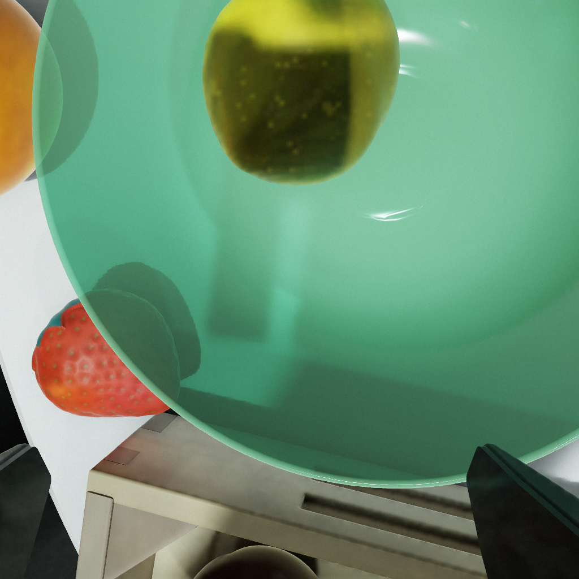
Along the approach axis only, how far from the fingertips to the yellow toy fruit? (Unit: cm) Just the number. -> 8.8
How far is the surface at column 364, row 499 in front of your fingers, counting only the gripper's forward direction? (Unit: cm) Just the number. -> 4.0
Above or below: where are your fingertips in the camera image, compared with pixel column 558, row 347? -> Below
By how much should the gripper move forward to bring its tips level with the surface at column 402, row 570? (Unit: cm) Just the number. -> 1.4
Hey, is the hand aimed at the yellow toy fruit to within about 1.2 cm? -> Nope
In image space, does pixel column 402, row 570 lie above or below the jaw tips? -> Below
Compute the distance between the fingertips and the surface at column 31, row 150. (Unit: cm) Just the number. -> 13.7
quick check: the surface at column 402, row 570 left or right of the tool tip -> right
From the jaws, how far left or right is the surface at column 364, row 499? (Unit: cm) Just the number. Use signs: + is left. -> -2.9
